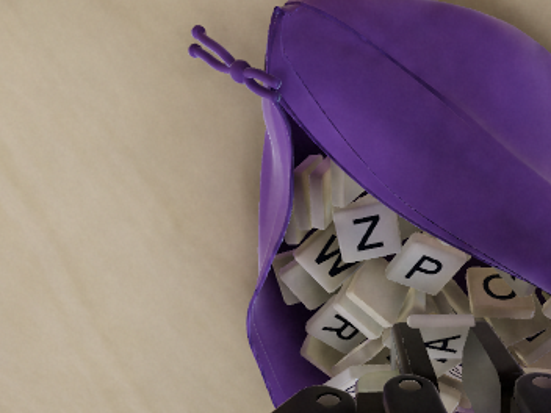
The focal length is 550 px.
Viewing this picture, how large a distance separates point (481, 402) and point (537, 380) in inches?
1.16

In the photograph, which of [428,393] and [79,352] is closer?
[428,393]

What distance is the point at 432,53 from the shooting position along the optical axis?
0.399 ft

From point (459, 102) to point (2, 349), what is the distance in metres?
0.20

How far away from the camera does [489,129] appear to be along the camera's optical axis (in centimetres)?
12.1

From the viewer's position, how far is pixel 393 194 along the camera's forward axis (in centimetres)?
12.9

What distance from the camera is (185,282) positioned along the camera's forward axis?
0.21 metres

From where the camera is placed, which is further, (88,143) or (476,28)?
(88,143)

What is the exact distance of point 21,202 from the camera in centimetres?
19.9

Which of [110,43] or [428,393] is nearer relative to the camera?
[428,393]

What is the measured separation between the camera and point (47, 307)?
0.22 m

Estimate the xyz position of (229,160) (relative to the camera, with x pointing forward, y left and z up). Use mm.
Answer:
(185, 15, 15)

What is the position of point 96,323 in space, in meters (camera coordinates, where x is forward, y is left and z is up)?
(0.219, 0.071, -0.047)

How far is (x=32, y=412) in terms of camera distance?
243mm

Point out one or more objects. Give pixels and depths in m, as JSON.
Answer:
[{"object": "tile", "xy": [374, 235], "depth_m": 0.169}, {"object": "off-white block", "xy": [437, 330], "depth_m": 0.155}]

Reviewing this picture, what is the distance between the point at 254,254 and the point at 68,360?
0.312 feet

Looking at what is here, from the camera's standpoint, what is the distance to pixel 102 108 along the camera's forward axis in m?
0.18

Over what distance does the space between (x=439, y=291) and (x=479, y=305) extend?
0.01 m
